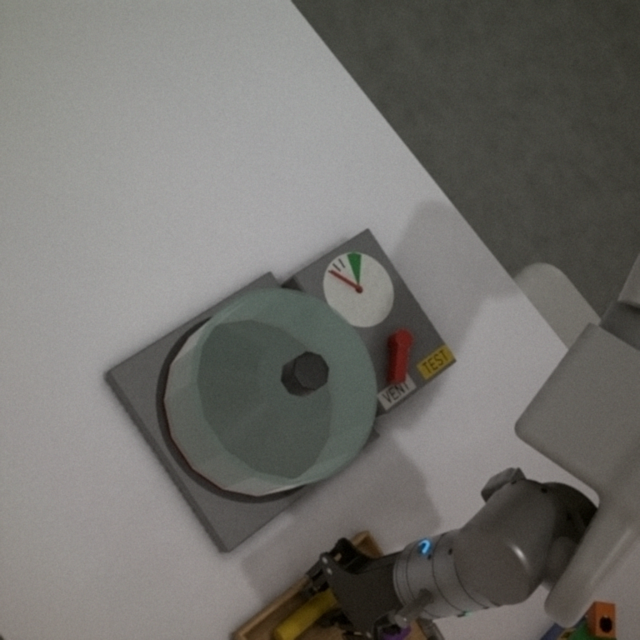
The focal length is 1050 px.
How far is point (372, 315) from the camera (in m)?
0.964
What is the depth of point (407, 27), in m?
2.096
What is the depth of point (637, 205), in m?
2.223
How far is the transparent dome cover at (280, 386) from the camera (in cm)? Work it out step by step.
Real span ~ 17.8 cm
Edges: (165, 416), (372, 364)
Span in the image = sqrt((372 - 165)**2 + (416 - 364)**2) = 213 px
Depth = focal length * real span / span in the image = 1050 * 17.8 / 213 = 87.7 cm
